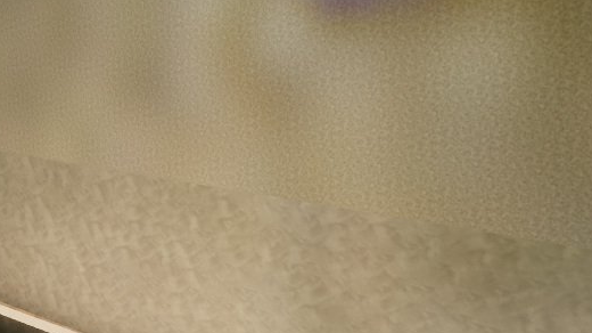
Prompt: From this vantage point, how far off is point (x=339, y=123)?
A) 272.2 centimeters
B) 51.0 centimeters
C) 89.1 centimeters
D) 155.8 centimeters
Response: C

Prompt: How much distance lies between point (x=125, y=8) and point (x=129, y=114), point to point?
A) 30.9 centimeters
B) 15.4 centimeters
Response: B

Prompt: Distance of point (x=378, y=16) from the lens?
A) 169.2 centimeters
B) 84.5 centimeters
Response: B

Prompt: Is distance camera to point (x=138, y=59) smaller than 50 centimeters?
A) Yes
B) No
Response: B

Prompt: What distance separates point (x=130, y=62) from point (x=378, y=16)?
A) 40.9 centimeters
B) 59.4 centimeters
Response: A

